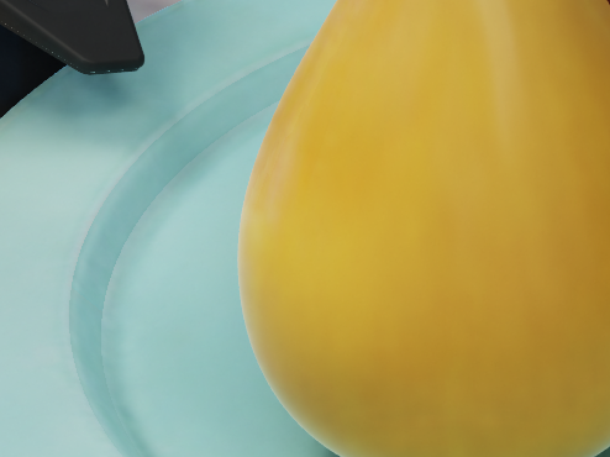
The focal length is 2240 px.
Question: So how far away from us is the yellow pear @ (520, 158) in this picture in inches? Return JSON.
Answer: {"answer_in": 11.7}

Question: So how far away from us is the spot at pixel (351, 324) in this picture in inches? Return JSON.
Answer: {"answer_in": 11.9}

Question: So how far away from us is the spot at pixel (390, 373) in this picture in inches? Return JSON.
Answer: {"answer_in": 11.8}

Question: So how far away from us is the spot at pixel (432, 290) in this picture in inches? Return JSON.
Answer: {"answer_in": 11.7}

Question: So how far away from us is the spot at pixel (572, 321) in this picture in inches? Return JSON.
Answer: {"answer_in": 11.7}

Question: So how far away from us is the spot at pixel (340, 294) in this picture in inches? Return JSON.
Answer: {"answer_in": 11.9}

